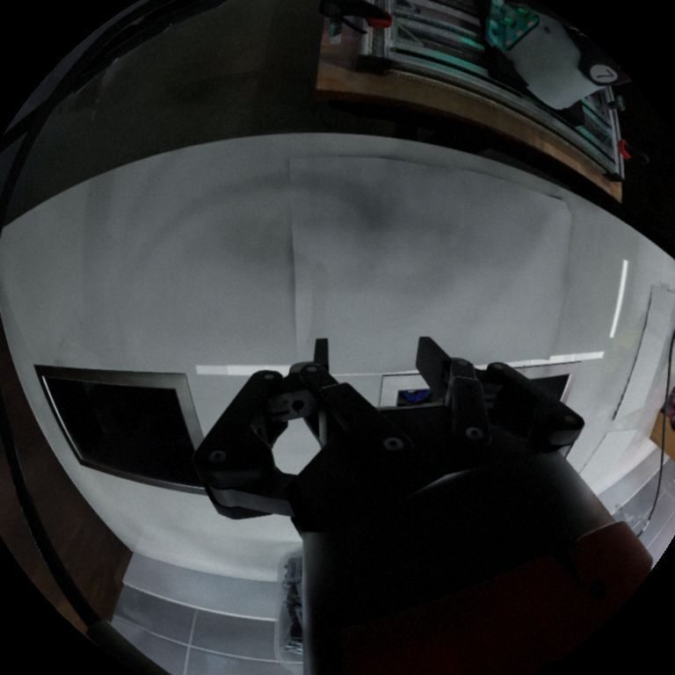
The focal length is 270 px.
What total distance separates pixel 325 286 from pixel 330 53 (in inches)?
12.23

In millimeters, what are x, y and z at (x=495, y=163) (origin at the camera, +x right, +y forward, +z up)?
(139, 175, 154)

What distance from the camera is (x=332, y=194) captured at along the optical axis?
0.180 metres

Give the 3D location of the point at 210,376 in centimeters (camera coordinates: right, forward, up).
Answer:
(-11.6, 22.6, -3.6)

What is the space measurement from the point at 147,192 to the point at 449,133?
0.417 m

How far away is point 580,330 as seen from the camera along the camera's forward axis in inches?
9.50

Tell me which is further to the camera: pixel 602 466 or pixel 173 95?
pixel 173 95

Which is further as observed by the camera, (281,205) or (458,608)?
(281,205)

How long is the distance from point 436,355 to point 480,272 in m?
0.118

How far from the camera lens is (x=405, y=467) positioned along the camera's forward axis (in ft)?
0.219

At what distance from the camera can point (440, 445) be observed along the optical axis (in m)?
0.074

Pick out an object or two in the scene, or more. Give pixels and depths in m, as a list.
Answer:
- white rectangular sheet [416,226]: 0.193 m

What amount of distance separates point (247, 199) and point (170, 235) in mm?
71

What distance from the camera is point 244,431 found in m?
0.077

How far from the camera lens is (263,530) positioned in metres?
0.321

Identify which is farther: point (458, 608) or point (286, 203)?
point (286, 203)

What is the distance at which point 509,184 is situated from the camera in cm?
18.0

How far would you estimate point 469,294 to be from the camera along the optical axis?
0.697ft
